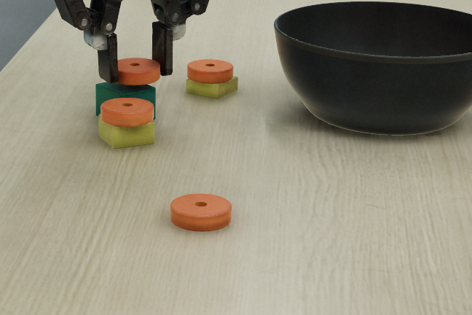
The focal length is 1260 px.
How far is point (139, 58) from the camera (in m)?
0.94
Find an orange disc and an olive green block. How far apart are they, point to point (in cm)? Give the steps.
Orange disc: at (147, 72), depth ≈ 90.9 cm
Olive green block: at (205, 89), depth ≈ 99.0 cm
Offset in the image plane ≈ 4.3 cm
Depth offset = 99.0 - 90.9 = 8.1 cm
Distance = sqrt(offset in the image plane^2 + depth offset^2) = sqrt(4.3^2 + 8.1^2) = 9.2 cm
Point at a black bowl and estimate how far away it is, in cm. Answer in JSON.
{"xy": [379, 67], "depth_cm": 86.3}
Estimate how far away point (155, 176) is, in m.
0.82
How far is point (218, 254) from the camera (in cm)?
71.0
